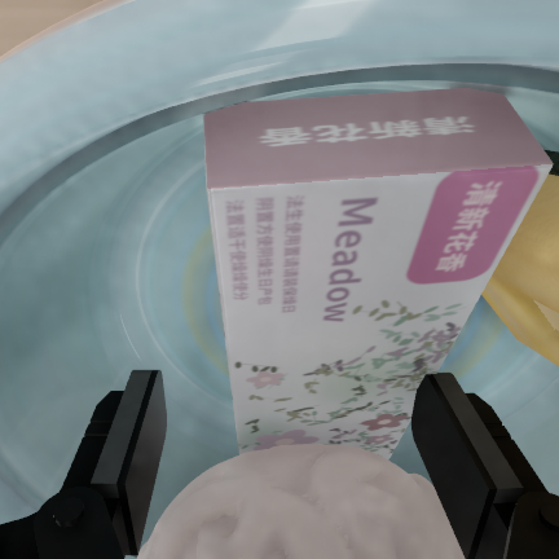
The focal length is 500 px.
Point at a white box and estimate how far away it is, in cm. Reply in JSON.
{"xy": [427, 218], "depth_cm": 8.0}
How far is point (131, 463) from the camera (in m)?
0.100
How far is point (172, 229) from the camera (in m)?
0.157
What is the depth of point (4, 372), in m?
0.136
